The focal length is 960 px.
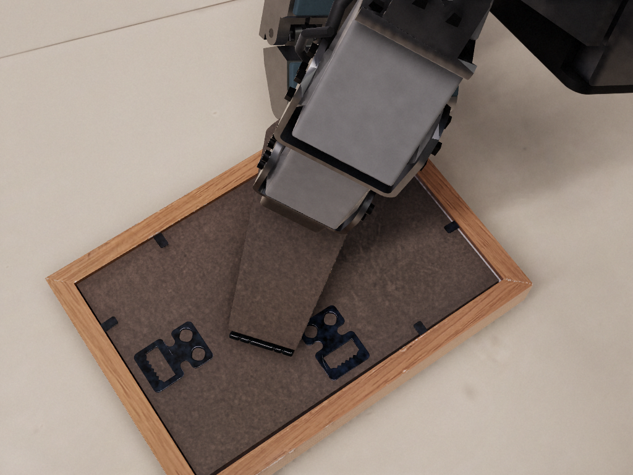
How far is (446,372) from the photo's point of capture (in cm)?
42.2

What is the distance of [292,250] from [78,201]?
129 millimetres

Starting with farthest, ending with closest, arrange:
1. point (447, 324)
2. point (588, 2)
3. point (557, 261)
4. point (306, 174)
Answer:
point (557, 261), point (447, 324), point (306, 174), point (588, 2)

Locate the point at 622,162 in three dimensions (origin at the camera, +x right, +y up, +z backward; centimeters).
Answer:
(14.9, 3.6, -46.5)

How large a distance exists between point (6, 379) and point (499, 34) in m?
0.294

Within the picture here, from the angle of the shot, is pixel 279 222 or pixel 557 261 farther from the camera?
pixel 557 261

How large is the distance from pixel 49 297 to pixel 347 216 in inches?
7.24

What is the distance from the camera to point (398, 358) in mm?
395

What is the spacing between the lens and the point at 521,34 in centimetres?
25.6

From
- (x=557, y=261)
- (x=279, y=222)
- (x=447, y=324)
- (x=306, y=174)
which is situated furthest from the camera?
(x=557, y=261)

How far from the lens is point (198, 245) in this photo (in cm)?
41.5

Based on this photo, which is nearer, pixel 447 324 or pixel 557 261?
pixel 447 324

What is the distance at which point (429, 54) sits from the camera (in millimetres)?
238

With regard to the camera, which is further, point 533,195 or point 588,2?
point 533,195

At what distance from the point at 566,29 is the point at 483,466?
0.756 ft

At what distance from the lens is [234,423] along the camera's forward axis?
38.5 cm

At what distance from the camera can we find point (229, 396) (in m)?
0.389

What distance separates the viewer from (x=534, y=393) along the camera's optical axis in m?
0.418

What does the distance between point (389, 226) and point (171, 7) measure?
0.573 ft

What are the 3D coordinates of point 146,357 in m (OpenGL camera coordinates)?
(-0.070, -0.049, -0.394)

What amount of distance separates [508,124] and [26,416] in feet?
0.864

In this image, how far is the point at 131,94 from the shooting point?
476 mm

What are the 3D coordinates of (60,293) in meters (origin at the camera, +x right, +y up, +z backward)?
(-0.108, -0.024, -0.404)
